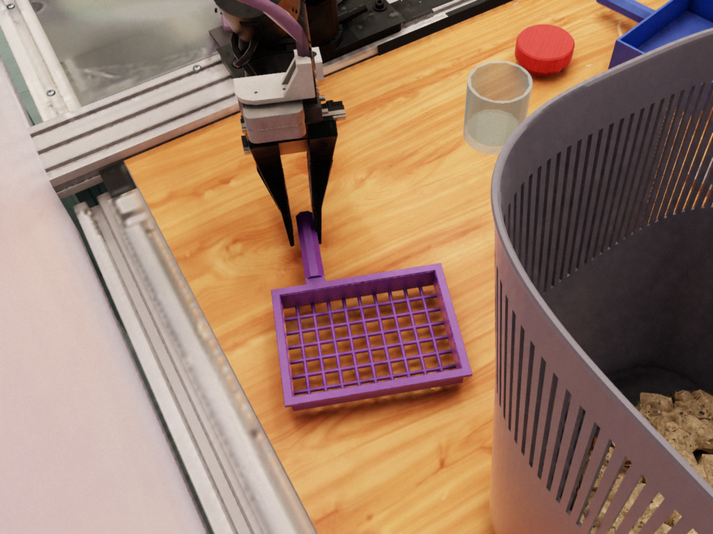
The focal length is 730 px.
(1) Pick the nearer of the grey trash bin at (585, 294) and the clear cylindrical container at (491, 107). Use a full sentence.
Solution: Comparing the grey trash bin at (585, 294) with the clear cylindrical container at (491, 107), the nearer to the camera is the grey trash bin.
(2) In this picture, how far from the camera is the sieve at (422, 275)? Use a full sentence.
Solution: In this image, the depth of the sieve at (422, 275) is roughly 60.8 cm.
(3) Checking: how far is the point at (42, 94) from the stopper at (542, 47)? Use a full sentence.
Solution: From the point at (42, 94) to the stopper at (542, 47) it is 54.5 cm.
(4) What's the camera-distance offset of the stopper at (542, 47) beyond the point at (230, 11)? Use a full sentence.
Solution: Relative to the camera, the stopper at (542, 47) is deeper than the point at (230, 11) by 24.8 cm.
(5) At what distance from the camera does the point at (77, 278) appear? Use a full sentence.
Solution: Looking through the camera, the point at (77, 278) is about 54.0 cm away.
